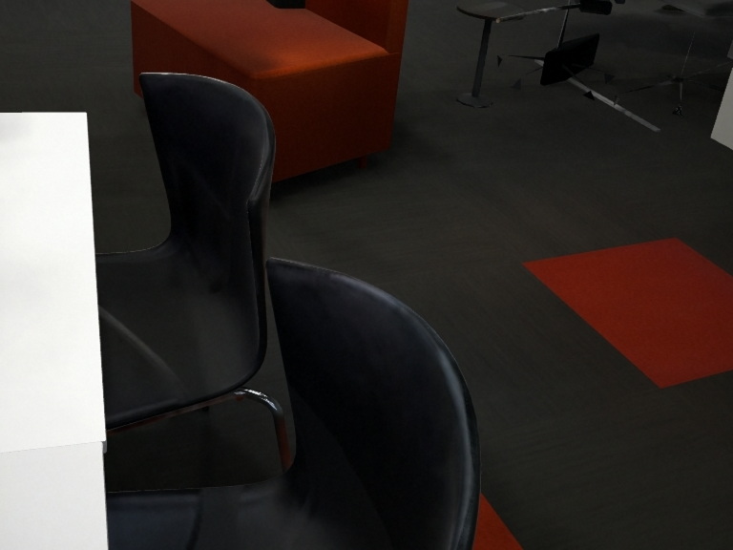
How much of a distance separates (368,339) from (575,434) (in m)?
1.19

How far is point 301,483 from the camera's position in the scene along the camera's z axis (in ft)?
3.44

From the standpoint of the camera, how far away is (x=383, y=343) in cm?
83.9

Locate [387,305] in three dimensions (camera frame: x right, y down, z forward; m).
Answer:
(0.021, 0.029, 0.826)

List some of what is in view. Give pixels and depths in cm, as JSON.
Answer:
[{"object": "chair", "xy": [171, 300], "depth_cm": 140.1}]

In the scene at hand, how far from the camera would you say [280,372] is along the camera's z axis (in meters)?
1.99

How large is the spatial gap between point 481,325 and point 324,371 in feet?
4.45

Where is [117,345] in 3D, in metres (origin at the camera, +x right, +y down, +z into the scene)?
(-0.372, 0.105, 1.278)

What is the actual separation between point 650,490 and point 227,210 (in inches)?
42.49

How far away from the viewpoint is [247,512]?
1.03 m

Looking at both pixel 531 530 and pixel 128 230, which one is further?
pixel 128 230

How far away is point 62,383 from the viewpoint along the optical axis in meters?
0.80

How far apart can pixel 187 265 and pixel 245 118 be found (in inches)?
12.97

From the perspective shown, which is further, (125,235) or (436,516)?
(125,235)

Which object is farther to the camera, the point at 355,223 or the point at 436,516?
the point at 355,223

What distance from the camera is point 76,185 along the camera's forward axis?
113.7 centimetres

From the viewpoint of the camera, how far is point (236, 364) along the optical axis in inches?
49.60

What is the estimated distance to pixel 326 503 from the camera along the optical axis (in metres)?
1.01
